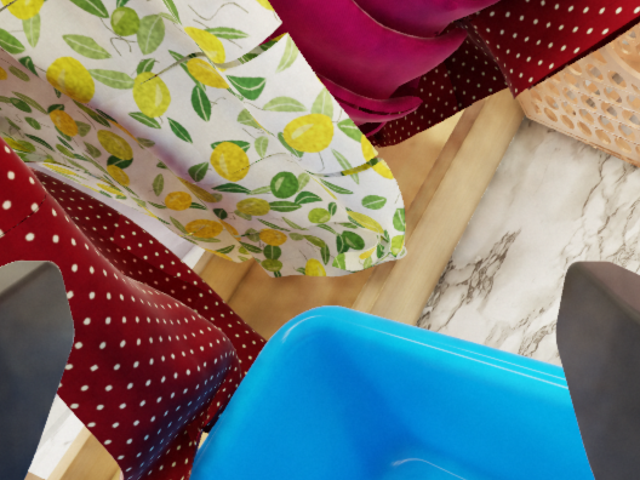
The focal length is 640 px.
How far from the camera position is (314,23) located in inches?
12.70

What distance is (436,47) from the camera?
1.130 ft

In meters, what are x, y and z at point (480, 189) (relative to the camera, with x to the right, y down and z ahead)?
(0.132, -0.041, 0.523)

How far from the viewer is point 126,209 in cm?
69.7

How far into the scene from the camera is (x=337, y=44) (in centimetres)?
33.1

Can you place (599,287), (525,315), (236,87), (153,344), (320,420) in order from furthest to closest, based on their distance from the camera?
(525,315) > (320,420) > (236,87) > (153,344) > (599,287)

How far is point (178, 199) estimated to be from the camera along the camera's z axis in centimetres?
50.8

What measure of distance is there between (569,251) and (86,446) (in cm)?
42.2

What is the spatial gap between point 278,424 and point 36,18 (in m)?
0.249

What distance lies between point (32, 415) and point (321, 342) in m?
0.302

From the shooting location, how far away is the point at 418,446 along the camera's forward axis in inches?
16.10

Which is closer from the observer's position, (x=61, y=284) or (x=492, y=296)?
(x=61, y=284)

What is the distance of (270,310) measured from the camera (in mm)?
583

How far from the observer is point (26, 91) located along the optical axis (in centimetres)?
44.2

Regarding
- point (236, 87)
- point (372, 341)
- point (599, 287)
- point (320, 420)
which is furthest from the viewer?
point (320, 420)

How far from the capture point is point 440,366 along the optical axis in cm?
29.3

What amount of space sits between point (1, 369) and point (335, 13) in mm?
283

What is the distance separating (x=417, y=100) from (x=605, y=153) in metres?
0.172

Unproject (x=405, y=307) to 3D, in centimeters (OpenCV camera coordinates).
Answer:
(6.4, 5.0, 47.3)

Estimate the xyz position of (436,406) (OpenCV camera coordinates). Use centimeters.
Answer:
(6.2, 8.9, 33.6)

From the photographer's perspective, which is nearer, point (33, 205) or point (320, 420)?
point (33, 205)

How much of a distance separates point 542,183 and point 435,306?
129 millimetres
